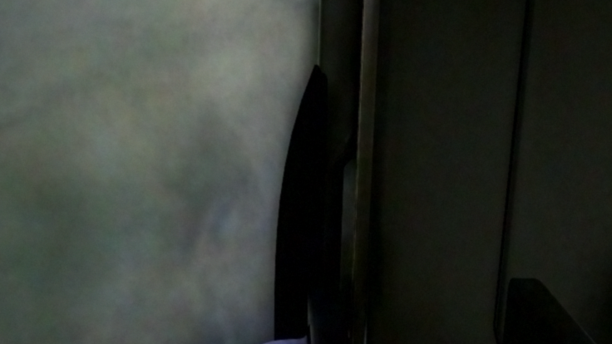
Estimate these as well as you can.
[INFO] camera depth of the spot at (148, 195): 5.0 in
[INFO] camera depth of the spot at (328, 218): 6.2 in
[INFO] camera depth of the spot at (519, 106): 7.3 in
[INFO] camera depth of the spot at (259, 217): 5.8 in
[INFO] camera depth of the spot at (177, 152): 5.1 in
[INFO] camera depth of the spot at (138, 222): 4.9 in
